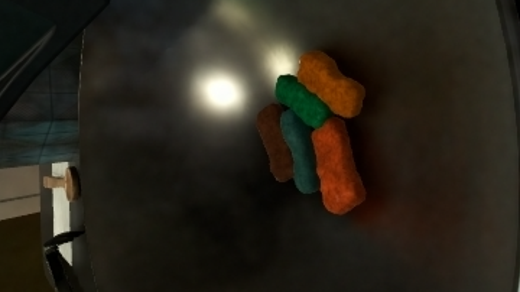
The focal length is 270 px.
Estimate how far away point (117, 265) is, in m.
0.087
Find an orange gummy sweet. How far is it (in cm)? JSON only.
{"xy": [344, 94], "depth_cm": 7.9}
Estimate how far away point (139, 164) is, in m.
0.106
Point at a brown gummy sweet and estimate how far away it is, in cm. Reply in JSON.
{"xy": [279, 166], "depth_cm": 9.9}
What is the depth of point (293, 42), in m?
0.097
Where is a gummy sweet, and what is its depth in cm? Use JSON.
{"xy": [338, 169], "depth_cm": 7.8}
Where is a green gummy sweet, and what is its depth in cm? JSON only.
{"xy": [305, 104], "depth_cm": 9.2}
